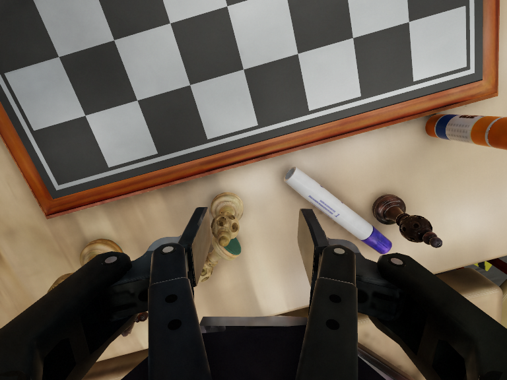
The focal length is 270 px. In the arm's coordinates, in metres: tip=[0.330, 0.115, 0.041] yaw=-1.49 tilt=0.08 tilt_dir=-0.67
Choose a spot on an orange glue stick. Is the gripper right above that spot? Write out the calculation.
Orange glue stick: at (482, 124)
Going straight down, the gripper lands at: (248, 178)
Error right in the picture ≈ 0.151 m
Error up in the picture ≈ 0.049 m
Picture right, in the arm's axes = (cos(yaw), sin(yaw)) = (cos(-1.49), sin(-1.49)) = (0.081, -0.997)
Picture up, in the arm's axes = (-sin(yaw), cos(yaw)) = (0.997, 0.081)
Move = error right * picture right + error up * picture up = 0.151 * (0.081, -0.997) + 0.049 * (0.997, 0.081) = (0.061, -0.147) m
New position = tip + move = (0.330, 0.115) + (0.061, -0.147) = (0.391, -0.032) m
Length of the move = sqrt(0.061^2 + (-0.147)^2) = 0.159 m
Lined up (within 0.02 m)? 0.159 >= 0.02, so no
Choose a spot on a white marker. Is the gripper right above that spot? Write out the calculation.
White marker: at (358, 221)
Going straight down, the gripper lands at: (248, 178)
Error right in the picture ≈ 0.094 m
Error up in the picture ≈ -0.036 m
Picture right, in the arm's axes = (cos(yaw), sin(yaw)) = (cos(-1.49), sin(-1.49)) = (0.081, -0.997)
Picture up, in the arm's axes = (-sin(yaw), cos(yaw)) = (0.997, 0.081)
Move = error right * picture right + error up * picture up = 0.094 * (0.081, -0.997) + (-0.036) * (0.997, 0.081) = (-0.028, -0.097) m
New position = tip + move = (0.330, 0.115) + (-0.028, -0.097) = (0.302, 0.018) m
Length of the move = sqrt((-0.028)^2 + (-0.097)^2) = 0.101 m
Lined up (within 0.02 m)? 0.101 >= 0.02, so no
